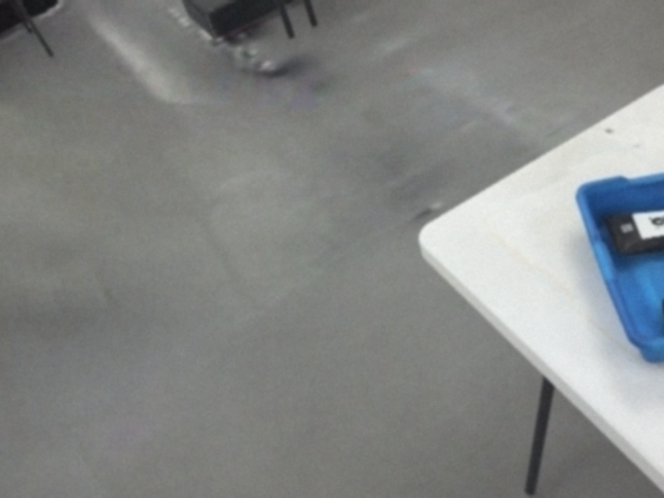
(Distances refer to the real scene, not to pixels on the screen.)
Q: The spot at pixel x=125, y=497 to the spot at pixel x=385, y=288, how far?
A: around 0.94 metres
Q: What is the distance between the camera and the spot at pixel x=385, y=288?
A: around 2.16 metres
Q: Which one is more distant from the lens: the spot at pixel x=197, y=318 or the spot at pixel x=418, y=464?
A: the spot at pixel x=197, y=318
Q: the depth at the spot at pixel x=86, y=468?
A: around 1.98 metres
